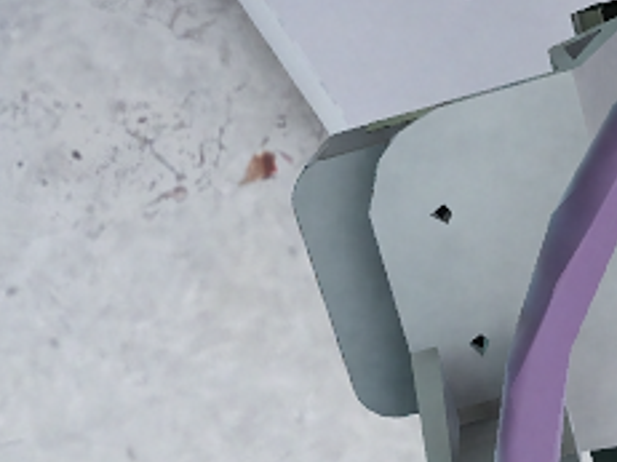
Operator: Depth of the white box seen at (x=305, y=81) from the viewer in millimeters?
Robot: around 349 mm
Operator: From this vantage point, how far off is the point at (x=273, y=9) in millimeters?
Robot: around 328 mm
Operator: How much is the distance from the white box seen at (x=305, y=81) to the point at (x=182, y=327) in millimeters?
Robot: around 85 mm
